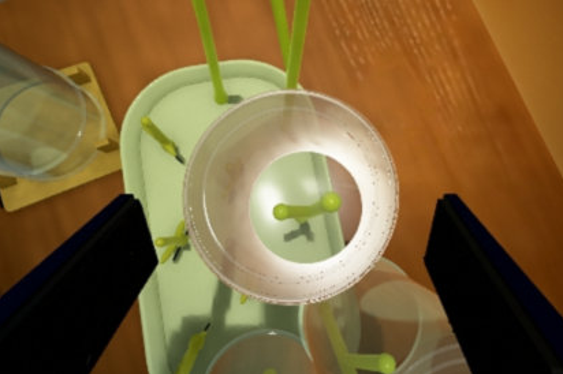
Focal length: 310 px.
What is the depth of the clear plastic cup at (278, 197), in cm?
9.8
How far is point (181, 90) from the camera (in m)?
0.280
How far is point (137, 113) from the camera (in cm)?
26.8
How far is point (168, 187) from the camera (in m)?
0.265
